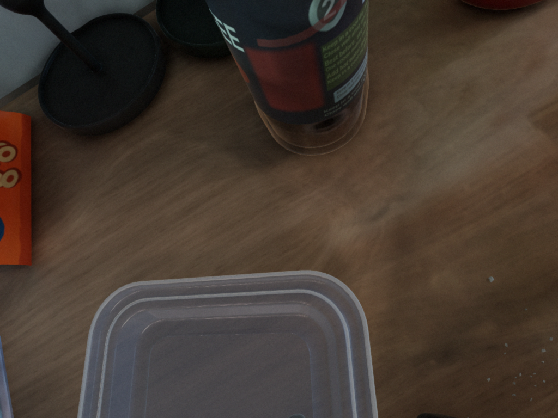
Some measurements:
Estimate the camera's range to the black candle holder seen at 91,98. In this image, the depth of the black candle holder seen at 91,98 is roughly 25.4 cm.
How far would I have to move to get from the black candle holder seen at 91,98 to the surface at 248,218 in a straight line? The surface at 248,218 lies at a distance from the black candle holder seen at 91,98 of about 15.7 cm.
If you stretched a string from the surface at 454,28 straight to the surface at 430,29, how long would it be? The distance from the surface at 454,28 to the surface at 430,29 is 1.4 cm.
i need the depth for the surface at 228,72 The surface at 228,72 lies at roughly 24.6 cm from the camera.
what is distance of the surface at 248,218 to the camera From the viewpoint of this photo, the surface at 248,218 is 20.7 cm away.
